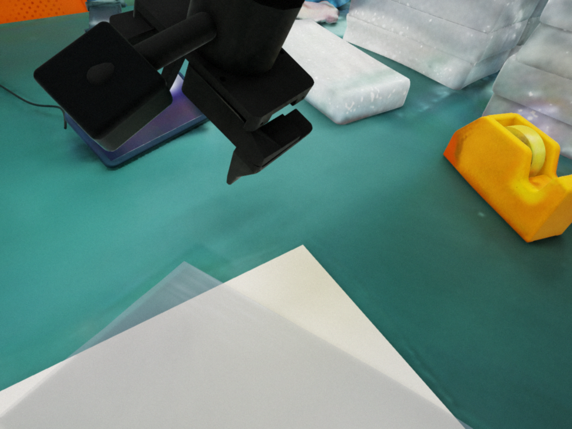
Checking the surface at (503, 427) against the tape dispenser @ (521, 196), the farther from the camera turns out to be the tape dispenser @ (521, 196).
In camera coordinates, the surface at (547, 318) has a depth of 12.6 in.
The surface at (313, 192) lies at roughly 16.3 in from the camera.
The image puts the surface at (93, 325) at a depth of 11.1 in.
The scene depth at the surface at (70, 229) is 13.7 in.
The surface at (331, 67) sits deeper in the scene than the surface at (412, 343), by 10.7 in.
